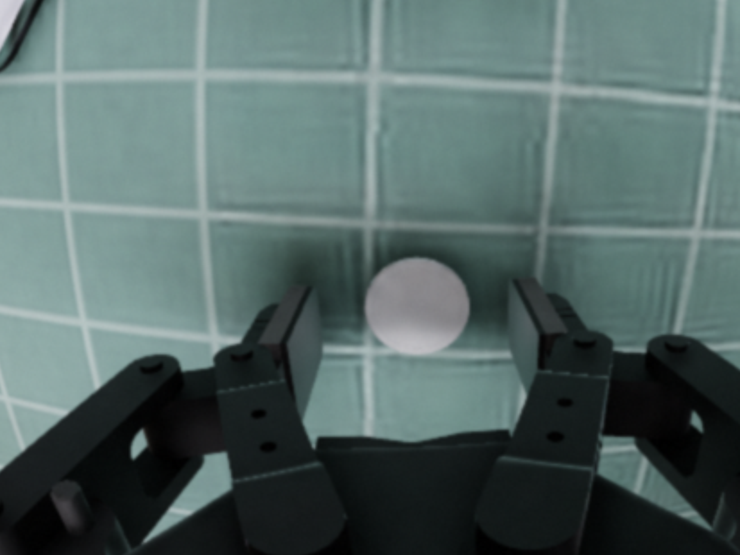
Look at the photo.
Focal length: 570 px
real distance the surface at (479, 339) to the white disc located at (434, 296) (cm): 2.1
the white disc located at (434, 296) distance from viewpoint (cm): 15.6
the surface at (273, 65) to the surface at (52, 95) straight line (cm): 7.1
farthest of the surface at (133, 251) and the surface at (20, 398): surface at (20, 398)
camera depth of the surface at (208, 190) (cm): 15.4
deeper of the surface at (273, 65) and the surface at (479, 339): surface at (479, 339)
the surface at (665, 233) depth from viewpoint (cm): 14.8
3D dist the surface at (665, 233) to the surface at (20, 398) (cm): 23.0
